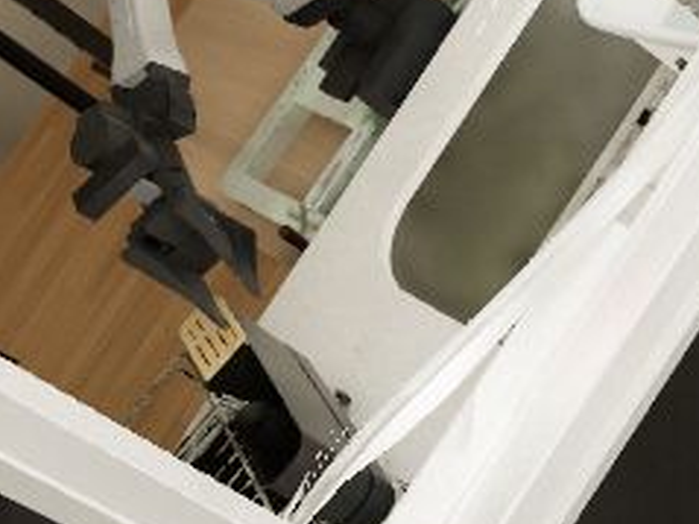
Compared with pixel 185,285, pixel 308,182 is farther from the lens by 0.79 meters.
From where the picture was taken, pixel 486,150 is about 2.17 meters away.
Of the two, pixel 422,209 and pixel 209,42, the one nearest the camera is pixel 422,209.
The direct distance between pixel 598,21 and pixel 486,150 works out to 0.20 meters.
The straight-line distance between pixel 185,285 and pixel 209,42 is 1.26 meters.
